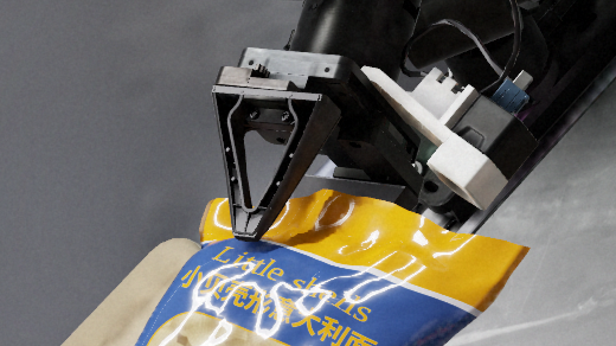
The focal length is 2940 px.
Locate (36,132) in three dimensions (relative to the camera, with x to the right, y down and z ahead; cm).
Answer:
(-18.9, -2.8, 204.2)

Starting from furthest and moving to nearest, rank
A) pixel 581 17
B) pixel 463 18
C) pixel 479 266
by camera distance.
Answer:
pixel 581 17 > pixel 463 18 > pixel 479 266

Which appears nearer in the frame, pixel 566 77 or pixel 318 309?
pixel 318 309

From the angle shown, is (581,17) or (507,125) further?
(581,17)

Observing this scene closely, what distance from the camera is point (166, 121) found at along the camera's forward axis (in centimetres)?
199.8

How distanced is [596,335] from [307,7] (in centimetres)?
32.9

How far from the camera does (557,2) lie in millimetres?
1851

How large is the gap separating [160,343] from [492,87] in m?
0.210

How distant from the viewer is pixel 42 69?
2.074 meters

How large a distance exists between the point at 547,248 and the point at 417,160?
103 millimetres

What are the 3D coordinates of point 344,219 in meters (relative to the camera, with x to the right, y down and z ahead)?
(0.018, 0.024, 1.477)

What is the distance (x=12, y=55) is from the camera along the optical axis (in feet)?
6.871

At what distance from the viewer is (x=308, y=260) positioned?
145.9 centimetres

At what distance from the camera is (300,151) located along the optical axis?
146.7cm

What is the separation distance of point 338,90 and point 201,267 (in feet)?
0.377

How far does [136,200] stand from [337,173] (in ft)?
1.372

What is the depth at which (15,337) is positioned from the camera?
194.5 cm

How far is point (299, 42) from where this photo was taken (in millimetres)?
1534

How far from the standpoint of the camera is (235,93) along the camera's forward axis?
4.879 ft

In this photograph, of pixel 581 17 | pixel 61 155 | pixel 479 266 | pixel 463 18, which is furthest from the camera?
pixel 61 155

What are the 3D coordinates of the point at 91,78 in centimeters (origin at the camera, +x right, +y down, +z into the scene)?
(-15.1, -6.6, 204.9)

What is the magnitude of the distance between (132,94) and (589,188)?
1.204 feet

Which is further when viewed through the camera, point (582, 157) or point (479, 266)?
point (582, 157)
